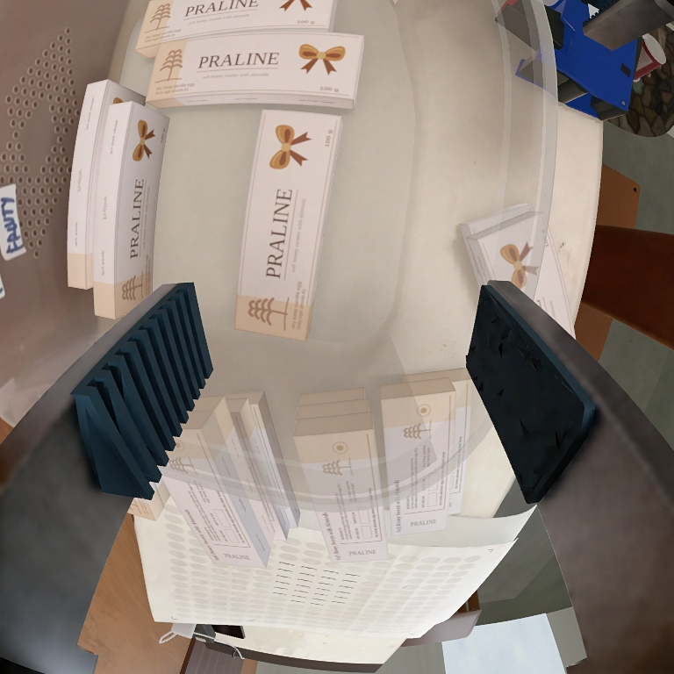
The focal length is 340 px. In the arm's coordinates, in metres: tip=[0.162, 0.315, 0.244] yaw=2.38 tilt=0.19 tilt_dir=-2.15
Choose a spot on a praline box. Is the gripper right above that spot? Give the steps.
Praline box: pixel (221, 79)
Where the gripper would land: (348, 255)
Error right in the picture ≈ -0.083 m
Error up in the picture ≈ 0.131 m
Picture right, in the arm's axes = (cos(yaw), sin(yaw)) = (cos(2.38), sin(2.38)) = (-0.724, 0.690)
Picture up, in the arm's axes = (-sin(yaw), cos(yaw)) = (-0.690, -0.724)
Move = error right × picture right + error up × picture up = -0.083 × (-0.724, 0.690) + 0.131 × (-0.690, -0.724) = (-0.030, -0.152) m
Target = tip + move = (0.162, 0.315) + (-0.030, -0.152) = (0.132, 0.163) m
Distance to move = √((-0.030)² + (-0.152)²) = 0.155 m
Lined up (within 0.02 m)? 0.155 ≥ 0.02, so no
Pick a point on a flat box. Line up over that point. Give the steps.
Flat box: pixel (293, 194)
Where the gripper would land: (348, 255)
Error right in the picture ≈ -0.034 m
Error up in the picture ≈ 0.042 m
Picture right, in the arm's axes = (cos(yaw), sin(yaw)) = (cos(2.38), sin(2.38)) = (-0.724, 0.690)
Picture up, in the arm's axes = (-sin(yaw), cos(yaw)) = (-0.690, -0.724)
Move = error right × picture right + error up × picture up = -0.034 × (-0.724, 0.690) + 0.042 × (-0.690, -0.724) = (-0.004, -0.054) m
Target = tip + move = (0.162, 0.315) + (-0.004, -0.054) = (0.158, 0.261) m
Distance to move = √((-0.004)² + (-0.054)²) = 0.054 m
Already lined up (within 0.02 m)? 0.054 ≥ 0.02, so no
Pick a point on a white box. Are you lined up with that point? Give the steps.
White box: pixel (115, 275)
Where the gripper would land: (348, 255)
Error right in the picture ≈ -0.158 m
Error up in the picture ≈ 0.001 m
Picture right, in the arm's axes = (cos(yaw), sin(yaw)) = (cos(2.38), sin(2.38)) = (-0.724, 0.690)
Picture up, in the arm's axes = (-sin(yaw), cos(yaw)) = (-0.690, -0.724)
Move = error right × picture right + error up × picture up = -0.158 × (-0.724, 0.690) + 0.001 × (-0.690, -0.724) = (0.114, -0.110) m
Target = tip + move = (0.162, 0.315) + (0.114, -0.110) = (0.276, 0.205) m
Distance to move = √(0.114² + (-0.110)²) = 0.158 m
Lined up (within 0.02 m)? 0.158 ≥ 0.02, so no
